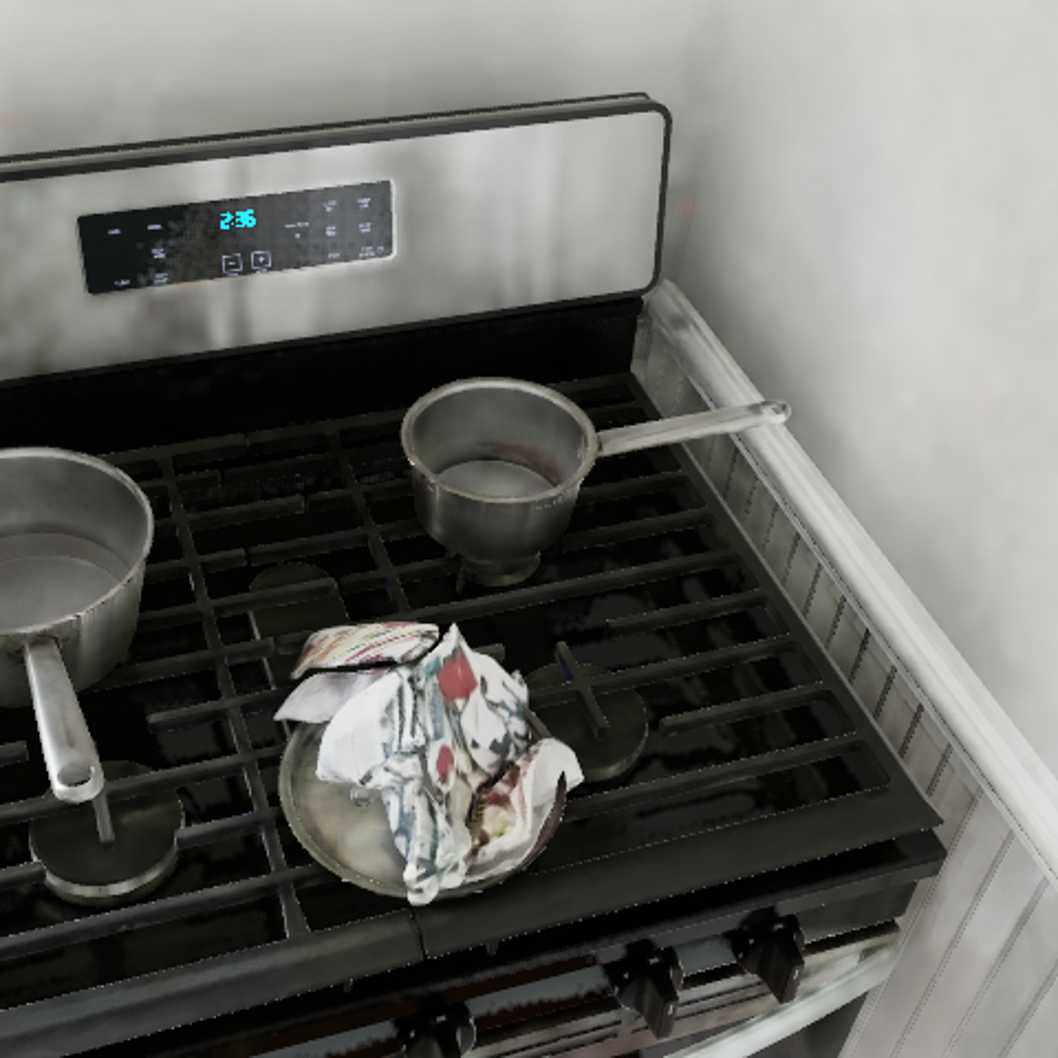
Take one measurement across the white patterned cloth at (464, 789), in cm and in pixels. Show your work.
True size: about 15.5 cm
Endpoints: (377, 670), (518, 863)
Size in the image = sqrt((518 - 377)^2 + (863 - 670)^2) = 239 px
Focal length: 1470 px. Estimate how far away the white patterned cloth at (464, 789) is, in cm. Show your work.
Distance from the camera = focal length * true size / size in the image = 1470 * 15.5 / 239 = 95.3 cm
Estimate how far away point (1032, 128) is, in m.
0.971
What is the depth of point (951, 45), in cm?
103.9
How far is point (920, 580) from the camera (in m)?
1.177
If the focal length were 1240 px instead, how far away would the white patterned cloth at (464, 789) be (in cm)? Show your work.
Distance from the camera = focal length * true size / size in the image = 1240 * 15.5 / 239 = 80.4 cm
